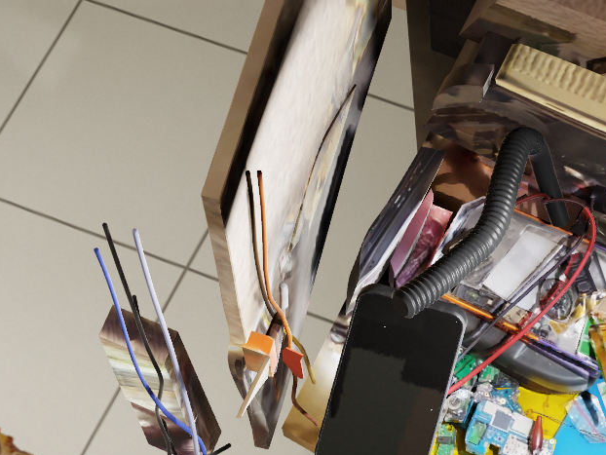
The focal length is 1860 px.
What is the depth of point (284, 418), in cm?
220.1
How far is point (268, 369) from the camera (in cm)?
131.3
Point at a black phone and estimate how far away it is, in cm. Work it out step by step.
Position in the image: (401, 374)
Opposite edges: (336, 370), (445, 400)
Apparent span = √((445 − 336)² + (400 − 370)²) = 113 px
Physical span ≈ 8.1 cm
Depth = focal length × physical span / apparent span = 1860 × 8.1 / 113 = 133.3 cm
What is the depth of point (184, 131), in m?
2.370
